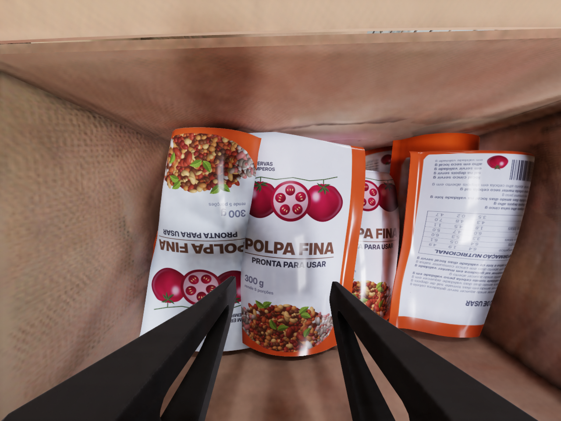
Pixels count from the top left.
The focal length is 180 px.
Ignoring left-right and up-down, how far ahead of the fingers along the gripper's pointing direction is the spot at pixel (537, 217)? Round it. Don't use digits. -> two inches
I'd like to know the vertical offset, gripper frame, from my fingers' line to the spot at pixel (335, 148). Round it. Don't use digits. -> up by three inches
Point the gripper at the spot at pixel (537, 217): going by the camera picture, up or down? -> up
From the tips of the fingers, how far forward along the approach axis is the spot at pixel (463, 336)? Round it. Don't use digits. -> one inch
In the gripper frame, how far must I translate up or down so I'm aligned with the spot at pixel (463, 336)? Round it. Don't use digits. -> down by three inches
